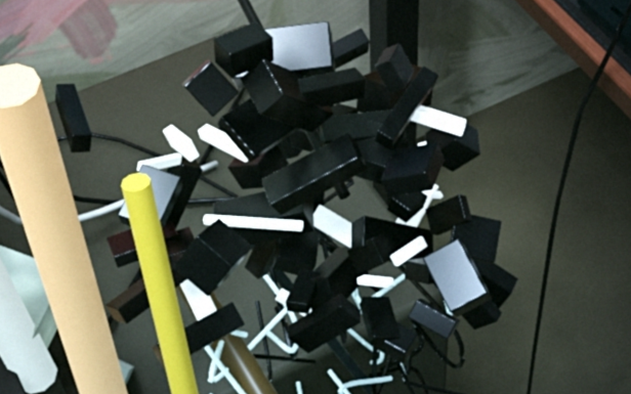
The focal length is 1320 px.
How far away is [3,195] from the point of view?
58.23 inches

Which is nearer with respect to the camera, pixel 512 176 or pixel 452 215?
pixel 452 215

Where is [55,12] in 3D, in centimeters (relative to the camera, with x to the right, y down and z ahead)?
(-32.1, -22.8, 162.7)

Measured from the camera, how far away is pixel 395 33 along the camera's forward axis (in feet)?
5.843

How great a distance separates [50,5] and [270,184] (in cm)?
89.0

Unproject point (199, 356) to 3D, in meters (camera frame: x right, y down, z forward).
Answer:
(-0.117, 0.161, 1.331)

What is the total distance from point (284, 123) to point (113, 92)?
31.97 inches

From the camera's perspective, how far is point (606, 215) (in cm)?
205.6

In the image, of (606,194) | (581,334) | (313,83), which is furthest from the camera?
(606,194)

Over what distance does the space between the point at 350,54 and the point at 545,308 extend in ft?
3.775

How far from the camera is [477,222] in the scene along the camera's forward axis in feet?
2.854

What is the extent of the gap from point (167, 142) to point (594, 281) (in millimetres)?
768

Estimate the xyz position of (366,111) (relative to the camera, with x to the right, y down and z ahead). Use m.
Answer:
(0.035, -0.059, 0.907)

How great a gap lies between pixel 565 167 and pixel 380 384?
0.329m

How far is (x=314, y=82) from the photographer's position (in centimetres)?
77.5

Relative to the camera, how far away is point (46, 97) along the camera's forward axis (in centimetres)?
171.6

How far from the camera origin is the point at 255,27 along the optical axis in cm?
75.3

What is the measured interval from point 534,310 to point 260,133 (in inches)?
48.45

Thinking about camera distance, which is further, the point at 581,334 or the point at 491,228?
the point at 581,334

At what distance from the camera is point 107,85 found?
158.3cm

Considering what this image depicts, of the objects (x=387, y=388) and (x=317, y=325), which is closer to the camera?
(x=317, y=325)

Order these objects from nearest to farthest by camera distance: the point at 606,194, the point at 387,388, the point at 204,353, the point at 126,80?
the point at 204,353
the point at 387,388
the point at 126,80
the point at 606,194

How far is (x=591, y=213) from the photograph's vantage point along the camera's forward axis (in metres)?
2.060
